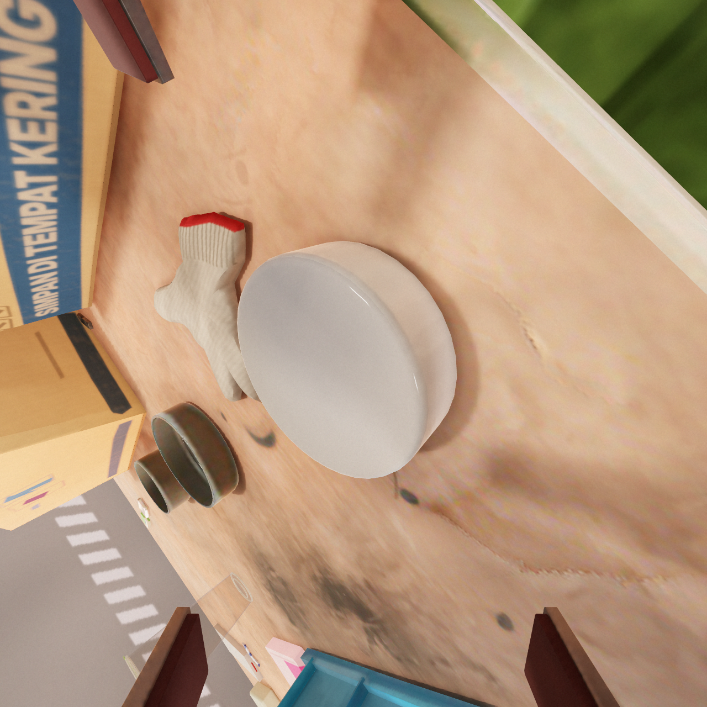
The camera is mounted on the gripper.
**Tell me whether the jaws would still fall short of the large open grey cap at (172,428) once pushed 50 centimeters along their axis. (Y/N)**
N

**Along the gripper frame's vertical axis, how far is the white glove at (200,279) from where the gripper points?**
up: 8.8 centimeters

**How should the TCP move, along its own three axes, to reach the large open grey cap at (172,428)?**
left: 22.2 centimeters, down: 9.7 centimeters and forward: 30.1 centimeters

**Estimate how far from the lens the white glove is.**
23.3 centimeters

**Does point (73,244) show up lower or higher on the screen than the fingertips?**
higher

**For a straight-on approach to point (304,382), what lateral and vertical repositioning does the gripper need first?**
left: 2.8 centimeters and up: 4.4 centimeters

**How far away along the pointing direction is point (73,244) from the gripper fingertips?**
27.4 centimeters

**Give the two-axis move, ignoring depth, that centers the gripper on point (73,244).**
left: 27.1 centimeters and up: 11.3 centimeters

